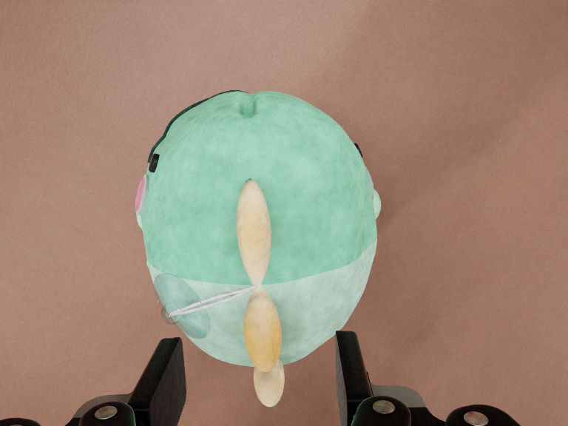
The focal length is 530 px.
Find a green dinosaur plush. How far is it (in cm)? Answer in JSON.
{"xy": [237, 206], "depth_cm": 18.5}
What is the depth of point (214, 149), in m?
0.188
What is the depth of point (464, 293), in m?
0.386
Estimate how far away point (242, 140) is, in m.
0.187
